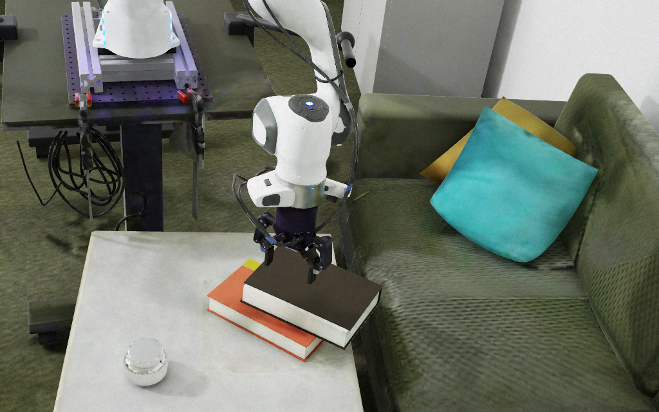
The point at 536,70 is at a depth of 2.82m.
Going straight from the silver lid at 140,351 to the teal cushion at 526,212 covers 0.94m.
In the comparison between the silver round container at 141,380 and the teal cushion at 526,212, the closer to the camera is the silver round container.
The segment joining the red book at 294,338 and the point at 78,123 has a length of 0.63m.
Comparing the point at 475,31 with the red book at 294,338, the nearer to the camera is the red book at 294,338.
